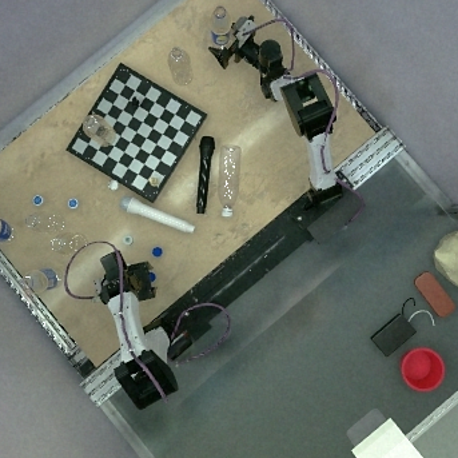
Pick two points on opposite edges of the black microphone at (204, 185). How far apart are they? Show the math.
True span ≈ 22.8 cm
Edges: (203, 213), (207, 136)
Span in the image = √((207 − 203)² + (213 − 136)²) = 77 px
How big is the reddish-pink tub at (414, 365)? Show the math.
True span ≈ 12.5 cm
Edges: (400, 369), (444, 369)
Span in the image = 444 − 400 = 44 px
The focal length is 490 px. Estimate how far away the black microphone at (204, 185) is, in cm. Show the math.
Distance from the camera = focal length × true span ÷ span in the image = 490 × 22.8 ÷ 77 = 145.1 cm
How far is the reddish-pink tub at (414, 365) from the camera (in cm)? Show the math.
Distance from the camera = focal length × true span ÷ span in the image = 490 × 12.5 ÷ 44 = 139.2 cm
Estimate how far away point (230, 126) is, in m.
1.505
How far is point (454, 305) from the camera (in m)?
1.438
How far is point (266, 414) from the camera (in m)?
1.446
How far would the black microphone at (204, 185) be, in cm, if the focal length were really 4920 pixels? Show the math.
Distance from the camera = focal length × true span ÷ span in the image = 4920 × 22.8 ÷ 77 = 1456.8 cm
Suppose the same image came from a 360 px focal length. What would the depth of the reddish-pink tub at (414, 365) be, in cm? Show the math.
Distance from the camera = focal length × true span ÷ span in the image = 360 × 12.5 ÷ 44 = 102.3 cm
